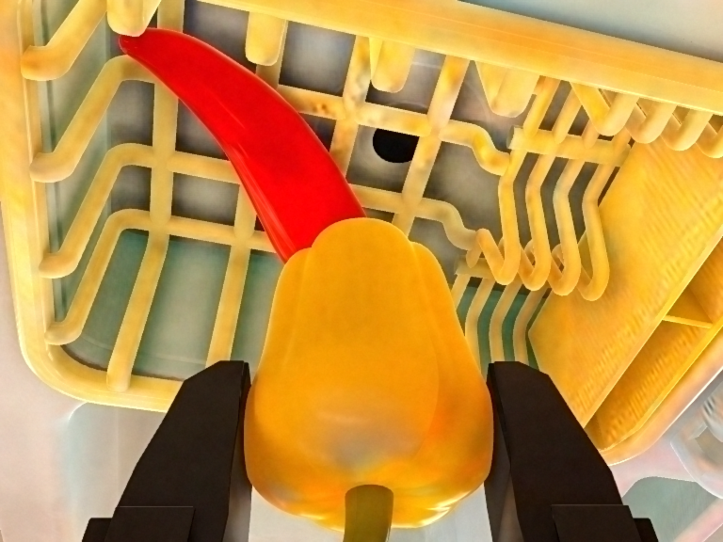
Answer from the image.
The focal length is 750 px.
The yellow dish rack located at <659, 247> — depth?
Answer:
18.7 cm
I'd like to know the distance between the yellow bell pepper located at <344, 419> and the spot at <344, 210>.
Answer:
9.4 cm
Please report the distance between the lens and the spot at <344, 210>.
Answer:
20.5 cm
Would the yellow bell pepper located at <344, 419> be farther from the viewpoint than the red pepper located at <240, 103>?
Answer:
no
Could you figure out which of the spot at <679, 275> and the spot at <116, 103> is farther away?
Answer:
the spot at <116, 103>
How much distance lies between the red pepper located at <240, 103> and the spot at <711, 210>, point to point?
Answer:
11.3 cm
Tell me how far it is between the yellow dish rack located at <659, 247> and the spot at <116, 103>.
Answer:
15.4 cm
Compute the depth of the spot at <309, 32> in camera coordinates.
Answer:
20.1 cm
